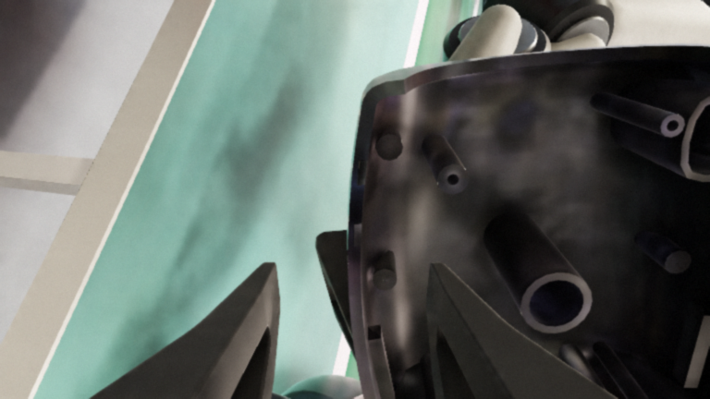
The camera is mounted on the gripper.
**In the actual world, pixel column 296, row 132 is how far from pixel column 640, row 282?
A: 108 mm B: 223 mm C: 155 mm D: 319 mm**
B

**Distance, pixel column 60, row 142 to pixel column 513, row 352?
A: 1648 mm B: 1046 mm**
B

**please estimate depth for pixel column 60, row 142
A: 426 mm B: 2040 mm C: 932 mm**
C

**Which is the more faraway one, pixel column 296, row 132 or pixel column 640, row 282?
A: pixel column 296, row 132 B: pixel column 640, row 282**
A

